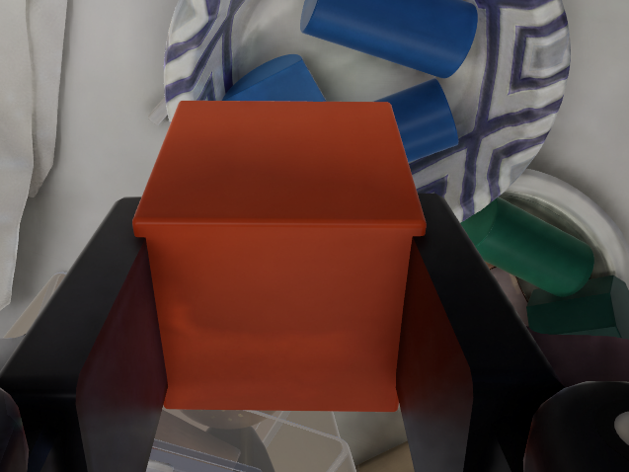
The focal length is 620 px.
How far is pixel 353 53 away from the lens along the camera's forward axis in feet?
0.849

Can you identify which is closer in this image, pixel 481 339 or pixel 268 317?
pixel 481 339

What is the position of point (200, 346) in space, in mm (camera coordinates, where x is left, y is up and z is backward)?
(13, -13, -71)

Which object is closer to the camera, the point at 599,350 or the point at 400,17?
the point at 599,350

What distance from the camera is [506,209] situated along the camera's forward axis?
280 millimetres

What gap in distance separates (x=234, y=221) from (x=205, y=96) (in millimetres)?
187

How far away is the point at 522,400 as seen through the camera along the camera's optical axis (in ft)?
0.139

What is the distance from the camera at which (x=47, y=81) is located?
0.258m

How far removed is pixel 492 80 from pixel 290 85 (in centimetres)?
8.3

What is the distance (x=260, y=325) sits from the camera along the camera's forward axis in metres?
0.069

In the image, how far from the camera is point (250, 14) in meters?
0.239

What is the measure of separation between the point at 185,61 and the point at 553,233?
0.182m

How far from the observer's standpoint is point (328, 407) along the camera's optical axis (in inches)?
3.04

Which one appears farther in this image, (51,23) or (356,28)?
(51,23)

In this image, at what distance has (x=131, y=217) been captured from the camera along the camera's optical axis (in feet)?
0.217

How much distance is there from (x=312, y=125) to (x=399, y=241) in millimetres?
23

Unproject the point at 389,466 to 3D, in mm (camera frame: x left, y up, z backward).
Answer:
(-47, -145, -399)
